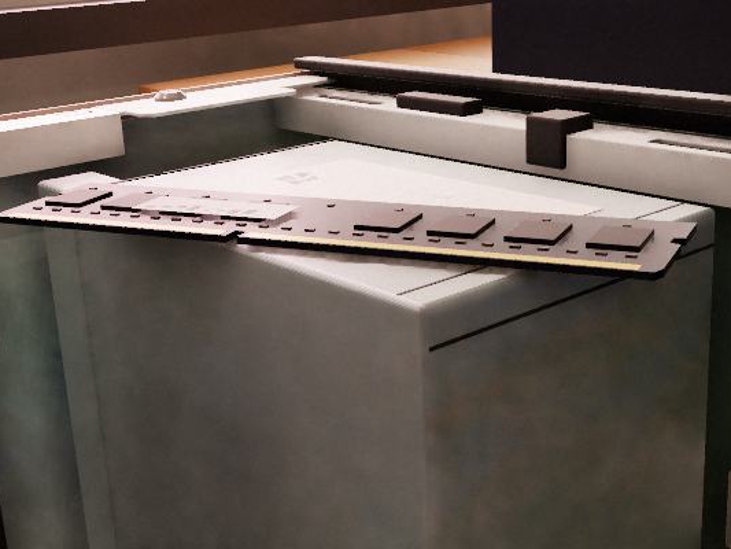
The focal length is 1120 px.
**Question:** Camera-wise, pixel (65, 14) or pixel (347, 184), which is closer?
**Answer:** pixel (347, 184)

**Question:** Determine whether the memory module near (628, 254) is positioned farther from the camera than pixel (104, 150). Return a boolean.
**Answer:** false

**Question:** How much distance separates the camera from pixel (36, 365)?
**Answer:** 11.5 in

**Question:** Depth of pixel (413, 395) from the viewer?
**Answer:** 6.9 in

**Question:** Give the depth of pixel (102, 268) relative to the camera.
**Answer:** 9.9 in

